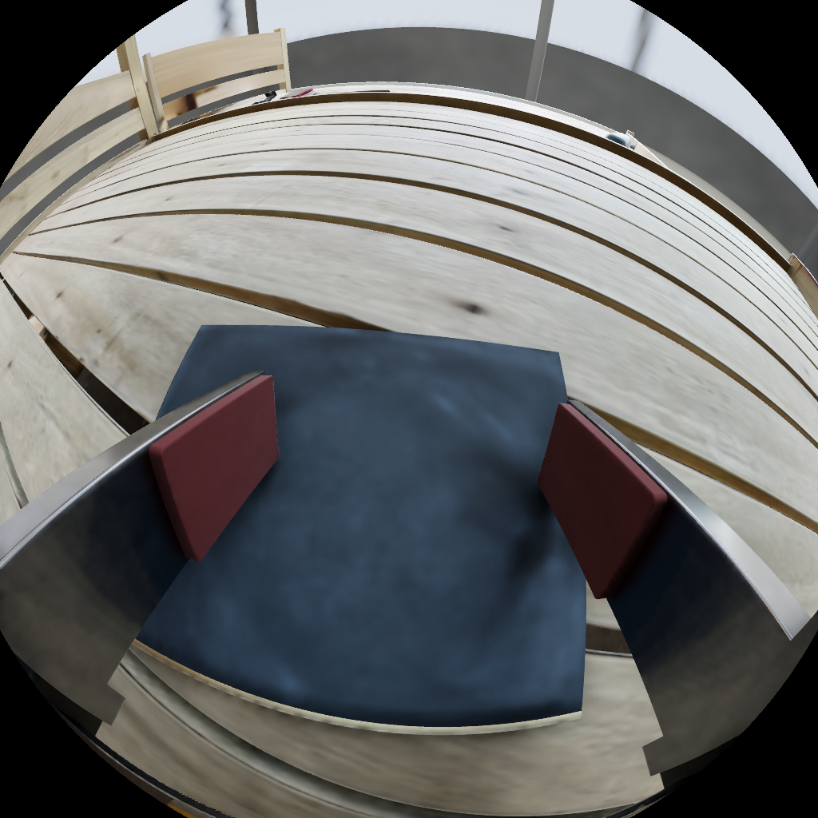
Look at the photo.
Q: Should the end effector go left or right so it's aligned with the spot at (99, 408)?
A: left
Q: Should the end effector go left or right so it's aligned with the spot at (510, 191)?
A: right
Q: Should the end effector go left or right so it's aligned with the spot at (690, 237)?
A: right
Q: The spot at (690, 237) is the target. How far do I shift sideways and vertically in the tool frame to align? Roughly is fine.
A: 0.28 metres right and 0.13 metres up
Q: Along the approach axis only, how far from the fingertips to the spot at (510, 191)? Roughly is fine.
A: 0.15 metres
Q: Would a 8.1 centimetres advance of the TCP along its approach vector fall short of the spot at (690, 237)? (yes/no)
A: yes
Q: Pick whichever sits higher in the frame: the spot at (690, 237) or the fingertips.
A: the spot at (690, 237)
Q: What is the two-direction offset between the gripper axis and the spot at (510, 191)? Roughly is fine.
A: 0.06 metres right and 0.11 metres up
